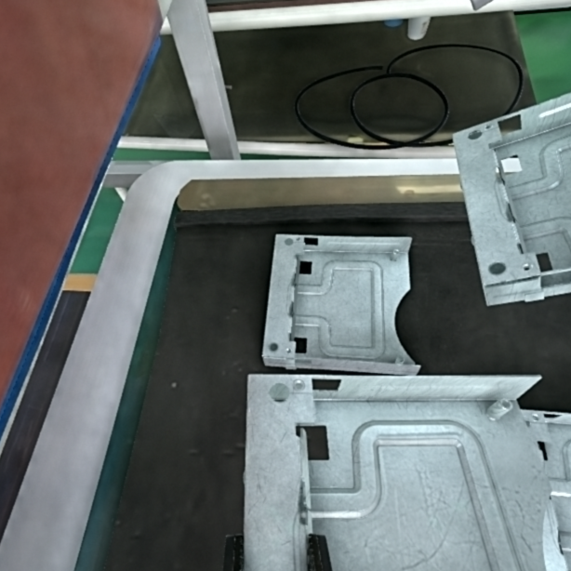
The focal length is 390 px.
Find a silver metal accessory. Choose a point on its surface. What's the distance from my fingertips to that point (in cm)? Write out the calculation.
Where the fingertips would meet: pixel (276, 555), depth ≈ 12.6 cm
Silver metal accessory: pixel (338, 328), depth ≈ 32.3 cm
Ahead = object depth − fingertip depth = 32.3 − 12.6 = 19.7 cm
Right of the fingertips ≈ 5.8 cm
Down from the fingertips ≈ -6.2 cm
Straight-line distance = √(ahead² + right² + down²) = √(19.7² + 5.8² + (-6.2)²) = 21.5 cm
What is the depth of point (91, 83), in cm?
12.7
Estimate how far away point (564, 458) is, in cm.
25.5
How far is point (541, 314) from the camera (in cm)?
30.4
